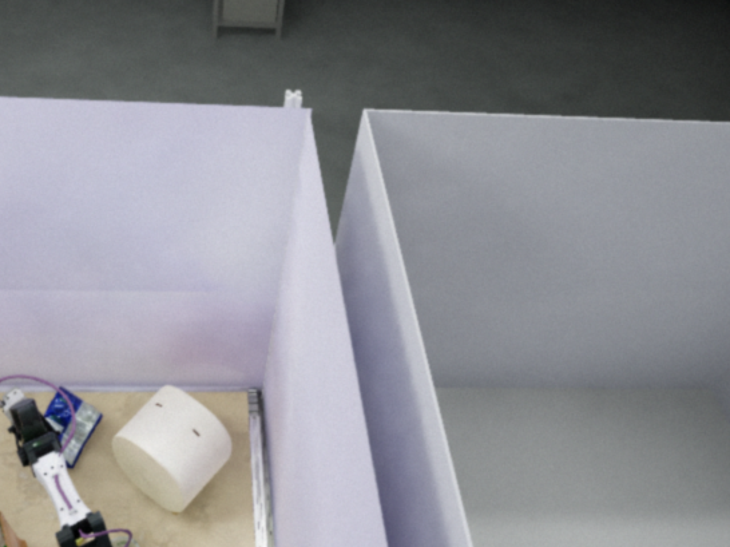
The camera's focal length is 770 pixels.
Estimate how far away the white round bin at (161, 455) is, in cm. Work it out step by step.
Physical size ≈ 23.0 cm
Edges: (137, 413), (207, 482)
Size in pixels = √((207 - 137)² + (482 - 413)²) = 98 px
Depth = focal length · physical size / size in pixels = 770 · 23.0 / 98 = 180.7 cm
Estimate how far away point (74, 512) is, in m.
1.51
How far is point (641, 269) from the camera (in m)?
1.88
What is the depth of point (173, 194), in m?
1.65
